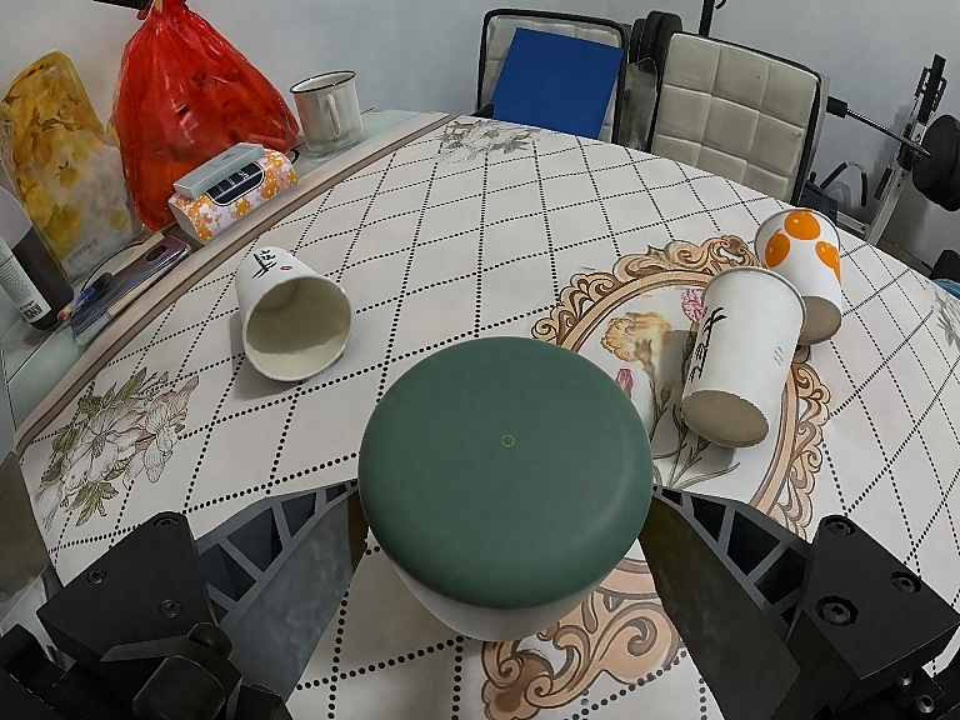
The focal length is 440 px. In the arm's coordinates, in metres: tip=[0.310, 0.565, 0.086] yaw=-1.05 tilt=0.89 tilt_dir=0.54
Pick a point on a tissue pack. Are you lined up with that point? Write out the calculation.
Tissue pack: pixel (221, 213)
Spot straight below the gripper: (503, 565)
Gap right in the picture ~ -0.300 m
Gap up in the picture ~ 0.311 m
Picture right, in the arm's axes = (cos(yaw), sin(yaw)) = (cos(-1.05), sin(-1.05)) = (0.498, -0.867)
Picture up, in the arm's axes = (-sin(yaw), cos(yaw)) = (0.867, 0.498)
Move = gap right * picture right + gap up * picture up = -0.300 * (0.498, -0.867) + 0.311 * (0.867, 0.498) = (0.120, 0.415) m
Target = tip + move = (0.310, 0.565) + (0.120, 0.415) = (0.430, 0.980) m
Length of the move = sqrt(0.120**2 + 0.415**2) = 0.432 m
Lined up (within 0.02 m)? 0.432 >= 0.02, so no
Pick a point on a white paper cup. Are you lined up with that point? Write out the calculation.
White paper cup: pixel (748, 310)
Spot straight below the gripper: (503, 565)
Gap right in the picture ~ 0.136 m
Gap up in the picture ~ 0.112 m
Picture right, in the arm's axes = (cos(yaw), sin(yaw)) = (cos(-1.05), sin(-1.05)) = (0.498, -0.867)
Picture up, in the arm's axes = (-sin(yaw), cos(yaw)) = (0.867, 0.498)
Move = gap right * picture right + gap up * picture up = 0.136 * (0.498, -0.867) + 0.112 * (0.867, 0.498) = (0.165, -0.062) m
Target = tip + move = (0.310, 0.565) + (0.165, -0.062) = (0.475, 0.503) m
Length of the move = sqrt(0.165**2 + (-0.062)**2) = 0.176 m
Lined up (within 0.02 m)? 0.176 >= 0.02, so no
